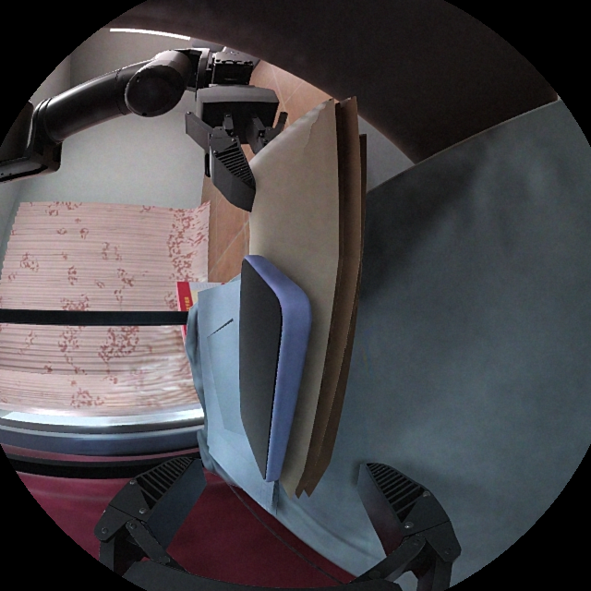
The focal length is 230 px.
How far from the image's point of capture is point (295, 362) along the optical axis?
0.088m

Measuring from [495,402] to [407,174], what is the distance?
0.125 metres

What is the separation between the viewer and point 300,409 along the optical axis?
0.104 m

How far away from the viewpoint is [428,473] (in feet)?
0.277

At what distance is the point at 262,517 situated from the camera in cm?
35.6

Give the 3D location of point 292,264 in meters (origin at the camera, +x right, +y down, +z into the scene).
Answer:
(-0.001, -0.014, 0.100)

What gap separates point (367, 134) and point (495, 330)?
1.411 feet

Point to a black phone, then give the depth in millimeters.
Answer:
(263,308), 100 millimeters

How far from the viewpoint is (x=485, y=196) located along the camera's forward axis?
7.2 centimetres

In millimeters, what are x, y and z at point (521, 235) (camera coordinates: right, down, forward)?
(95, -25, 60)

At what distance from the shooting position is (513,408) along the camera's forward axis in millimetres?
58

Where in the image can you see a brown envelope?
[324, 411]

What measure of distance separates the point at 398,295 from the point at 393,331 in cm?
2.0

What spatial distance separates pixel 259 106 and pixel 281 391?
9.02 inches

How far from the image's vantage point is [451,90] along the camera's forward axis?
0.075 m

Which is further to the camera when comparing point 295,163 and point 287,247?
point 287,247

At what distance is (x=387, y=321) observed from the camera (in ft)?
0.391

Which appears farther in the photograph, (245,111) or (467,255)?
(245,111)

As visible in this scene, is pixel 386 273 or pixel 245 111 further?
pixel 245 111

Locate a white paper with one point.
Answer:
(228, 450)
